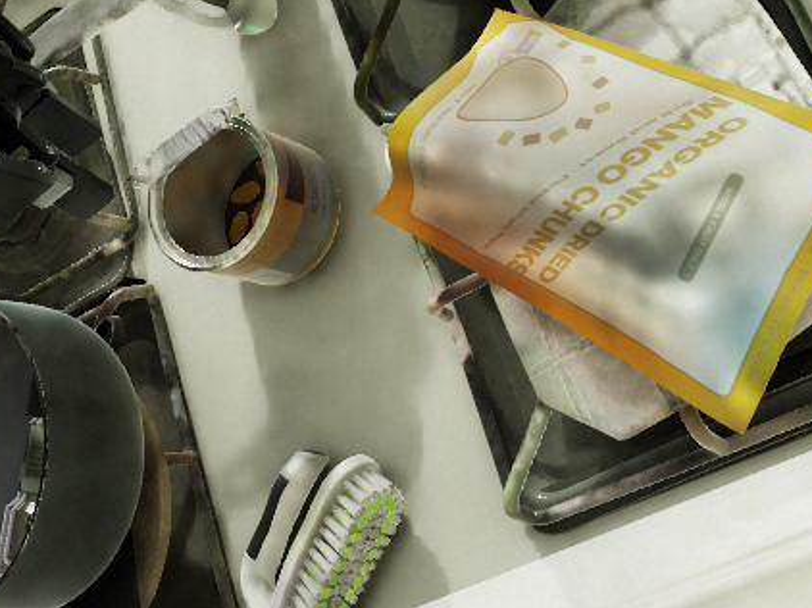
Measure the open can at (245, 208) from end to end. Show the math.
Physical span ≈ 10.8 cm
Endpoints: (156, 148), (321, 259)
Span in pixels = √((321 - 156)² + (259 - 148)²) = 199 px
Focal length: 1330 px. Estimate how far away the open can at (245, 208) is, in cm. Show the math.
Distance from the camera = focal length · physical span / span in pixels = 1330 · 10.8 / 199 = 72.2 cm
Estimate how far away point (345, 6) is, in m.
0.760
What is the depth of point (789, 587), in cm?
30.0
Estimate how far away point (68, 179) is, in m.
0.592
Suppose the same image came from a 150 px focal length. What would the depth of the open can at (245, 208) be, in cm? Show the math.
Distance from the camera = focal length · physical span / span in pixels = 150 · 10.8 / 199 = 8.1 cm
